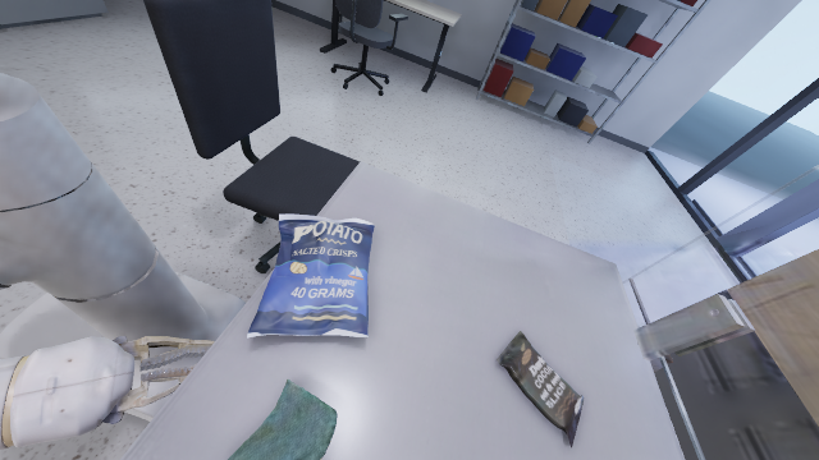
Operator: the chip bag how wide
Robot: 0.127 meters
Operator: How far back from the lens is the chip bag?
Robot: 0.370 meters
